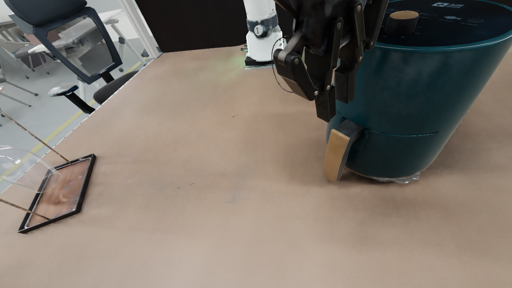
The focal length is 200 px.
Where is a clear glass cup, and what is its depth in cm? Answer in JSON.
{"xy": [32, 172], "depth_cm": 43.3}
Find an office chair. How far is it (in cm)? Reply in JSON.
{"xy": [101, 95], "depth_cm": 158.1}
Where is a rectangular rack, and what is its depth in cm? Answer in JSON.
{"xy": [64, 205], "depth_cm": 49.6}
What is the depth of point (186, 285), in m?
0.342
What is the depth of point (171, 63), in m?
1.021
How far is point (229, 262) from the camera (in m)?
0.356
